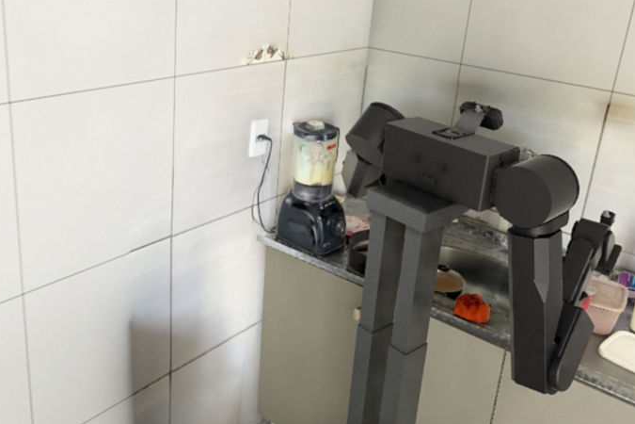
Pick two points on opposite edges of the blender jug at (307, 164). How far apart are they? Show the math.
Real size ~ 12.8 cm
Opposite edges: (293, 164), (335, 165)
Size in pixels = sqrt((335 - 293)**2 + (165 - 164)**2) = 42 px
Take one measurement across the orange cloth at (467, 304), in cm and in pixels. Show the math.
Real size ~ 9.1 cm
Opposite edges: (455, 301), (490, 311)
Size in pixels = sqrt((490 - 455)**2 + (311 - 301)**2) = 36 px
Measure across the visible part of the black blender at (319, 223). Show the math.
Real size ~ 22.2 cm
Opposite edges: (277, 217), (346, 227)
Size in pixels = sqrt((346 - 277)**2 + (227 - 217)**2) = 70 px
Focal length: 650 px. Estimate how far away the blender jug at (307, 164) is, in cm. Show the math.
Depth = focal length * real size / size in pixels = 650 * 12.8 / 42 = 198.1 cm
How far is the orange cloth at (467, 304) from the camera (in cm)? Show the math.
Depth = focal length * real size / size in pixels = 650 * 9.1 / 36 = 164.3 cm
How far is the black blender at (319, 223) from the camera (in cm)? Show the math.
Depth = focal length * real size / size in pixels = 650 * 22.2 / 70 = 206.1 cm
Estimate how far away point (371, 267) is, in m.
1.43
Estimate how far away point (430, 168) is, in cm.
135.8
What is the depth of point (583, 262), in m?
1.37
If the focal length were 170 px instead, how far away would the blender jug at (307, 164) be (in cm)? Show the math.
Depth = focal length * real size / size in pixels = 170 * 12.8 / 42 = 51.8 cm
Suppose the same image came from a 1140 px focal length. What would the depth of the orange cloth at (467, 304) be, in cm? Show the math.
Depth = focal length * real size / size in pixels = 1140 * 9.1 / 36 = 288.2 cm
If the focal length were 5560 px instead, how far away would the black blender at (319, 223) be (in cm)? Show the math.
Depth = focal length * real size / size in pixels = 5560 * 22.2 / 70 = 1763.3 cm
